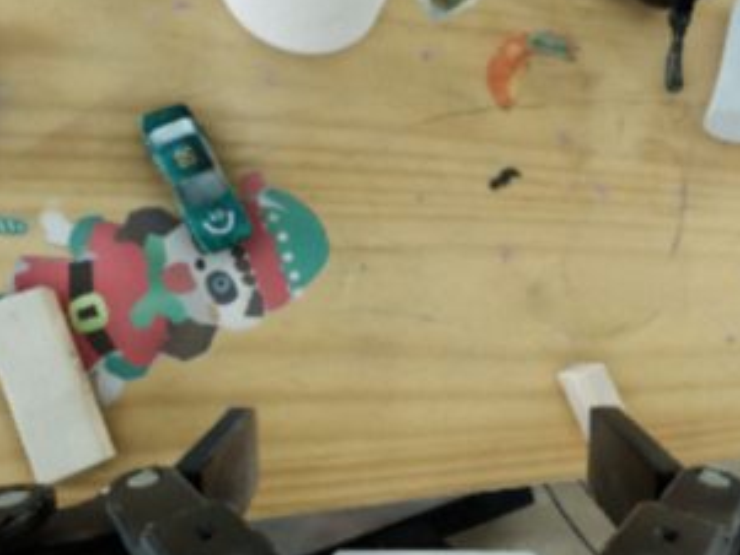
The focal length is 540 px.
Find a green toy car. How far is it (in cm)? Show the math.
Position in the image: (195, 197)
Endpoints: (159, 110), (232, 247)
Size in pixels = √((232 - 159)² + (247 - 110)²) = 155 px
True size ≈ 7.0 cm
Depth = focal length · true size / size in pixels = 540 · 7.0 / 155 = 24.4 cm
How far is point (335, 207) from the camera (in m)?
0.271
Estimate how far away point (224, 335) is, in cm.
24.6
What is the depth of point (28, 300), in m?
0.215
